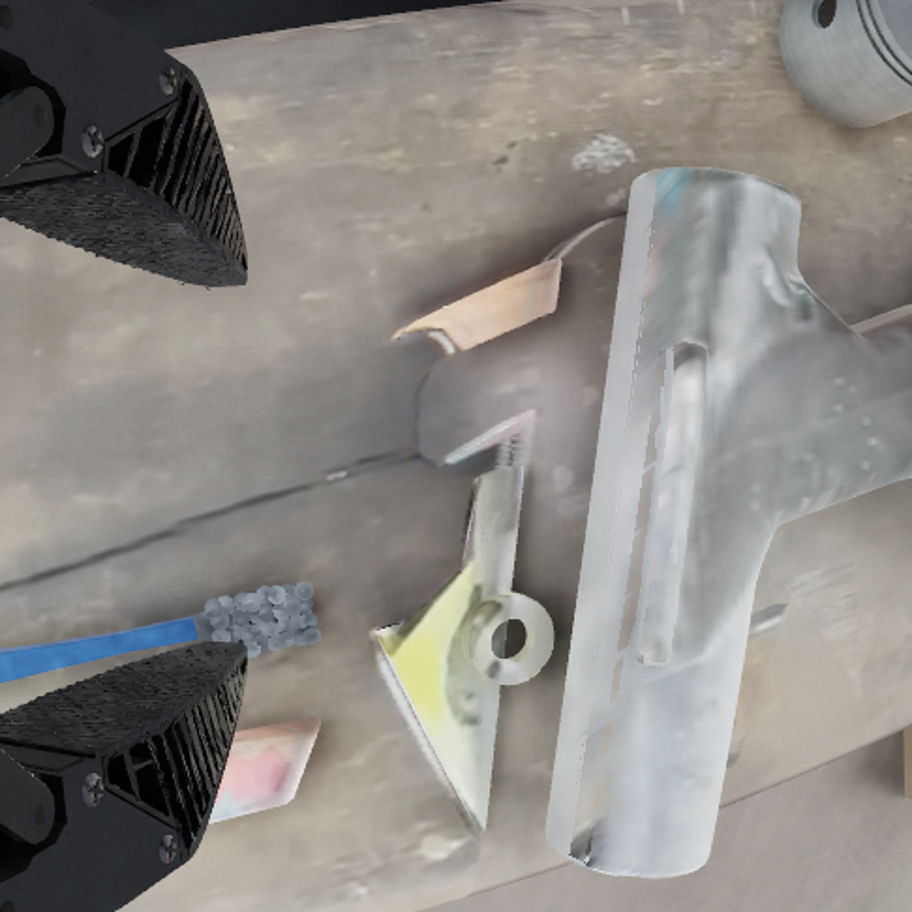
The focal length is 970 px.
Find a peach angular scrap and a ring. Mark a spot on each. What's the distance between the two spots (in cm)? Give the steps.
Peach angular scrap: at (490, 303), depth ≈ 28.2 cm
Ring: at (488, 668), depth ≈ 28.4 cm
Difference across the image ≈ 10.9 cm
Depth difference = 28.4 − 28.2 = 0.2 cm
Distance = √(difference across the image² + depth difference²) = √(10.9² + 0.2²) = 10.9 cm
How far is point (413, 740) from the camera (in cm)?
28.7
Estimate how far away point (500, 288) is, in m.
0.283
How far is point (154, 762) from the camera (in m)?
0.135
